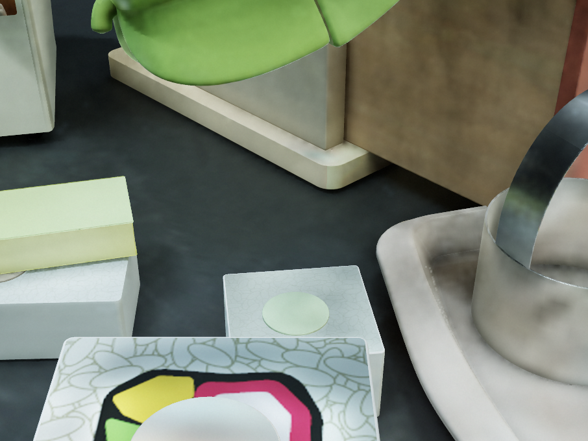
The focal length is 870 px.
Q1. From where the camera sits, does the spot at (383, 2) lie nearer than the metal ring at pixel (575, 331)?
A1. yes

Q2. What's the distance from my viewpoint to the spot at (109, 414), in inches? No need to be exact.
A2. about 4 inches

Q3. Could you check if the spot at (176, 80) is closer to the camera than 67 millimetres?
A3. no

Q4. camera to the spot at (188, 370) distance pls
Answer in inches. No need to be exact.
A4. about 4 inches

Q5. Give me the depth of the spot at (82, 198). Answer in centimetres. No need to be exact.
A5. about 25 centimetres

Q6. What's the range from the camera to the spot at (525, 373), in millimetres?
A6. about 237 millimetres

